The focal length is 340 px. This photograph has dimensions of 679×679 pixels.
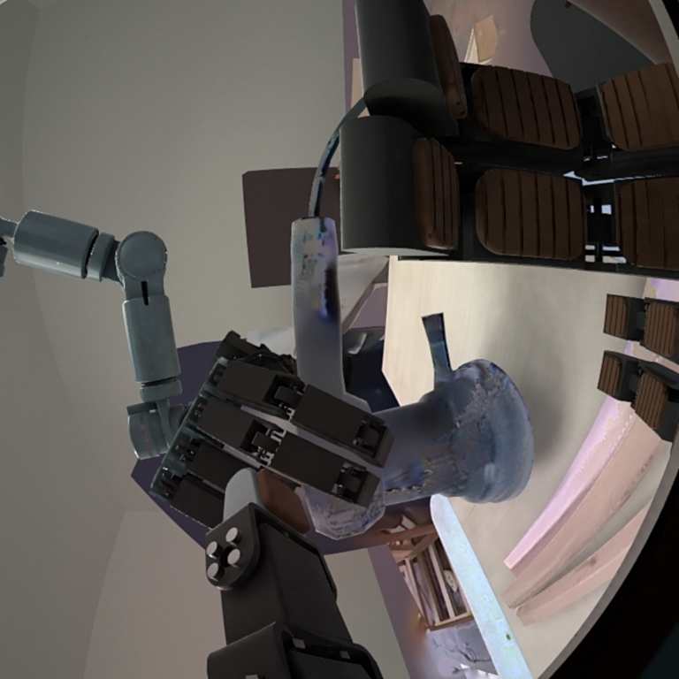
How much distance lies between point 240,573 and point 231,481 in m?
0.044

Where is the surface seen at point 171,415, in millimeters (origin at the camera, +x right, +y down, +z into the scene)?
(-217, 98, 387)

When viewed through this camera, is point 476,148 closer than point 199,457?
Yes

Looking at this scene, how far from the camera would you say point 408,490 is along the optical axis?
7.87 inches

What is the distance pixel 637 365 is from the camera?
0.109 metres

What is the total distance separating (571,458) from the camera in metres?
0.181

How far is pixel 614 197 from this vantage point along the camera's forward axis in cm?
5.2

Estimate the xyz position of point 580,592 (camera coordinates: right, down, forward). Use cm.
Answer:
(16.1, 17.0, 13.7)

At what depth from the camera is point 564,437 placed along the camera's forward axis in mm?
190

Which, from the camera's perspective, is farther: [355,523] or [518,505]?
[518,505]

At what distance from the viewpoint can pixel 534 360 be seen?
0.727 feet

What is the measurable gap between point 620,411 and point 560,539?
0.349 ft

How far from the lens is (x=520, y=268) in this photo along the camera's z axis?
0.227m

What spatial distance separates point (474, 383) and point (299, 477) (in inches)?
5.27

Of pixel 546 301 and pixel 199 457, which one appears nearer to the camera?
pixel 199 457

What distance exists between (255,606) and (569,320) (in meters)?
0.222

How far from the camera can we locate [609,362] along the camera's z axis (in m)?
0.122
